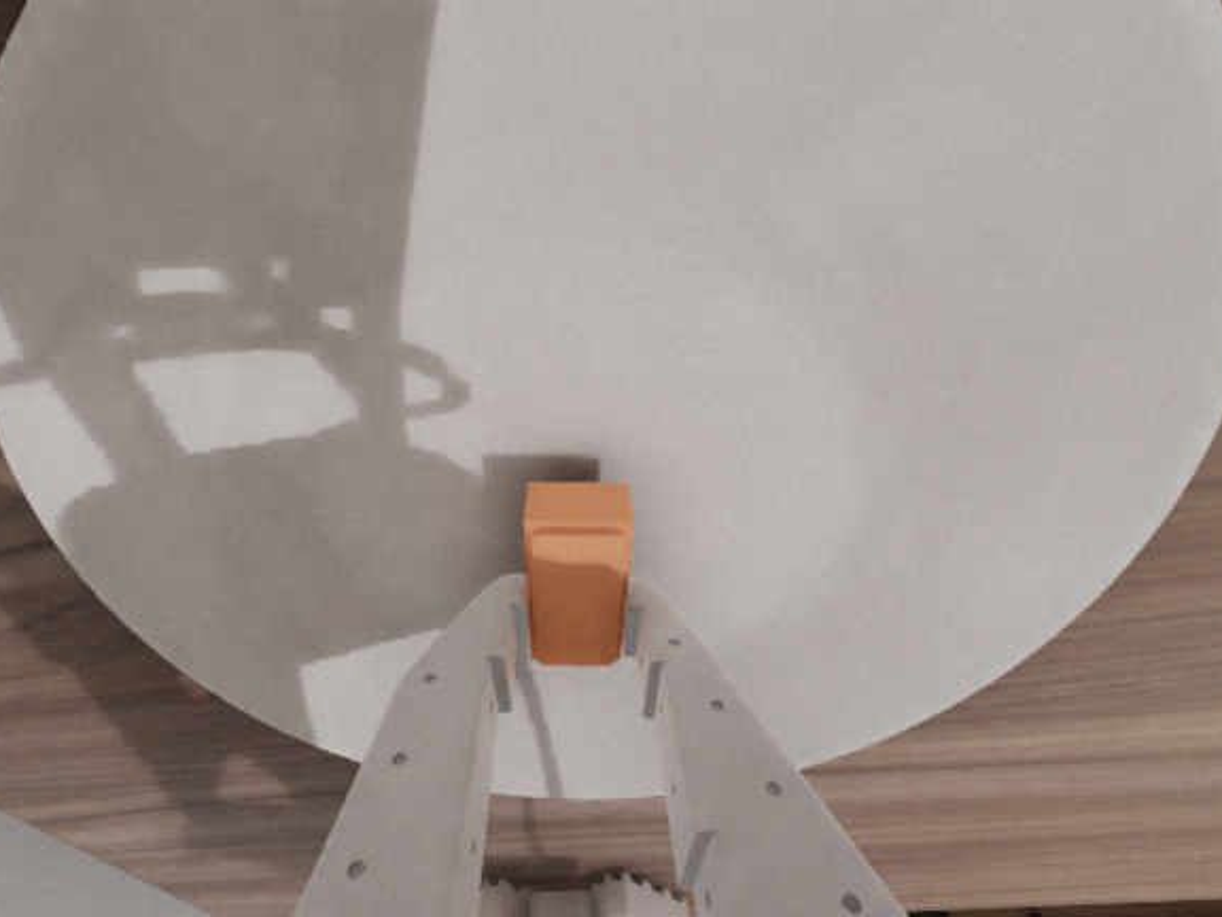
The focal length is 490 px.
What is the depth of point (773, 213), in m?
0.060
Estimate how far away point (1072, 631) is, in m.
0.119
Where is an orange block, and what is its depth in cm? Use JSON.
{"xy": [597, 525], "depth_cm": 6.9}
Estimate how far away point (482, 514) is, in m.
0.092
